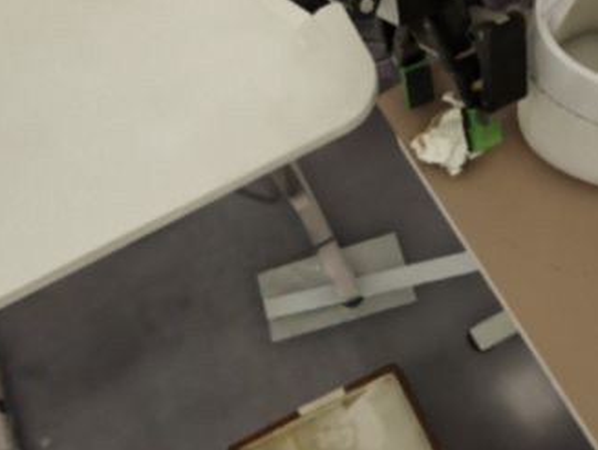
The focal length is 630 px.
farther object (the spot at pixel x=21, y=220 | the spot at pixel x=152, y=275): the spot at pixel x=152, y=275
point-to-point distance the spot at pixel x=544, y=397–the spot at pixel x=152, y=275: 0.9 meters
estimated depth of the spot at pixel x=330, y=154: 1.5 meters
viewer distance to the spot at pixel x=125, y=315: 1.5 meters
depth reading for the spot at pixel x=299, y=225: 1.5 meters
